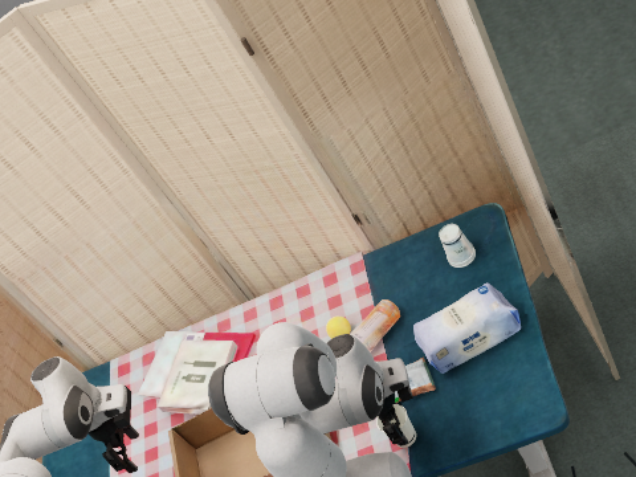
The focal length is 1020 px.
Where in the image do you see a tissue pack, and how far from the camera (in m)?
[496,314], 2.333 m

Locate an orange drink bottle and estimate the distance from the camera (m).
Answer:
(387, 318), 2.525 m

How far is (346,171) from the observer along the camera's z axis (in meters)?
2.648

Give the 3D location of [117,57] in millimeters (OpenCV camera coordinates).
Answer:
(-482, -434, 2447)

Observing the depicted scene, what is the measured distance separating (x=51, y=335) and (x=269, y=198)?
2.449ft

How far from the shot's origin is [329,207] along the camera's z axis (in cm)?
271.4

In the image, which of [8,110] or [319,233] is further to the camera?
[319,233]

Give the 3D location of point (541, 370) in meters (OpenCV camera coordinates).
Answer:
(0.500, 0.296, 2.291)

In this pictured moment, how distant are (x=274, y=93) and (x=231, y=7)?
0.815 feet

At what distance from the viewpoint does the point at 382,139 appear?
8.797 ft

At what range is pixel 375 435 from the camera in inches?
93.42

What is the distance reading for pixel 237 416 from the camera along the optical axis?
1.687m

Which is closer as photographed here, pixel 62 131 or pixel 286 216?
pixel 62 131

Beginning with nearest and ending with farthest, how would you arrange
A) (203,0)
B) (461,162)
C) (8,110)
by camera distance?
(203,0) < (8,110) < (461,162)

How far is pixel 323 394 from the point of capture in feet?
5.406

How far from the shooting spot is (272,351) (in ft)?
5.716

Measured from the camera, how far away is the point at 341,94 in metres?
2.541

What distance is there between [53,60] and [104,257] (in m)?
0.602

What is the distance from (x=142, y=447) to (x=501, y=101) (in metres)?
1.274
